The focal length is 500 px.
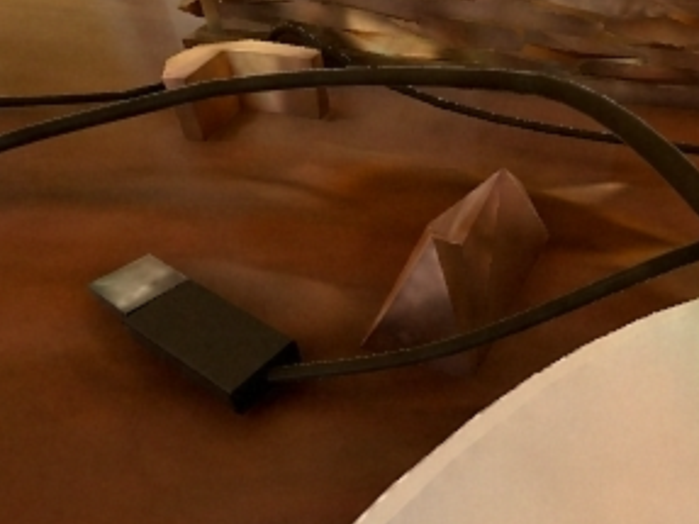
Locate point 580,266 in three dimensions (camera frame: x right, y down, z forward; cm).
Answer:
(5.5, 0.1, 10.7)

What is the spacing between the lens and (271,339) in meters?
0.09

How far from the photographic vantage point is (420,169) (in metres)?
0.14

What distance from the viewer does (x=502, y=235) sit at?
0.317 ft

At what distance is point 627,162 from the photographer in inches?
5.48

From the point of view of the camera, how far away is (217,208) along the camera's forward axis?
0.14 m

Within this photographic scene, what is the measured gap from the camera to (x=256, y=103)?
17.8 cm

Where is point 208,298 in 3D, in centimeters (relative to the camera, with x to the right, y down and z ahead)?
(-2.2, 0.7, 10.4)

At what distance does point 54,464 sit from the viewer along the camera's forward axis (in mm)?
91

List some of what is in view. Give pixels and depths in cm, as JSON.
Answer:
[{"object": "black cable", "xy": [205, 320], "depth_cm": 10.0}]

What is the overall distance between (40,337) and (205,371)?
37 mm

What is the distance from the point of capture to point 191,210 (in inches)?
5.48

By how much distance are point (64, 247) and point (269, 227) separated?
4.1 cm

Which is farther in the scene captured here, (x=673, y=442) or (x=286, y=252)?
(x=286, y=252)

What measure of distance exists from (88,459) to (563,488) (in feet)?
0.24

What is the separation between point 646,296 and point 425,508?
0.08m
